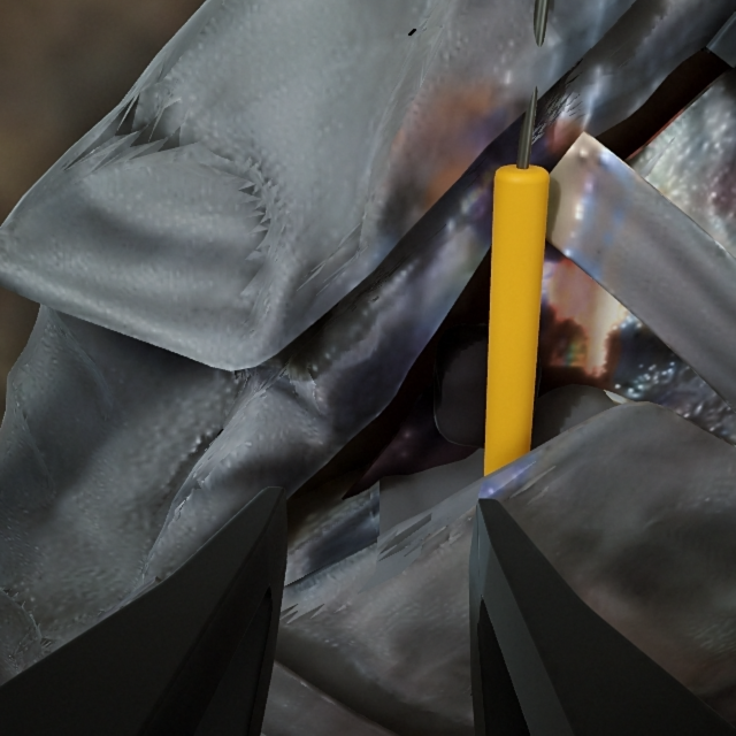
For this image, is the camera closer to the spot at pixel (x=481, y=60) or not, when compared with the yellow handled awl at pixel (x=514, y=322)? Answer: Yes
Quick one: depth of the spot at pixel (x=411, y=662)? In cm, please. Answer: About 21.7 cm
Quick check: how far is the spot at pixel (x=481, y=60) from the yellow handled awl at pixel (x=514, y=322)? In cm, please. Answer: About 5.6 cm
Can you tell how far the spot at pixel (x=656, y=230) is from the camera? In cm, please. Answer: About 16.2 cm
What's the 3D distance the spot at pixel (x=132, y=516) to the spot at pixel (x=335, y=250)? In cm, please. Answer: About 10.3 cm
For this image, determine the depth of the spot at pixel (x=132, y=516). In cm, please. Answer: About 21.4 cm
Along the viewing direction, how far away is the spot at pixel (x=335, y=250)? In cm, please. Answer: About 15.9 cm
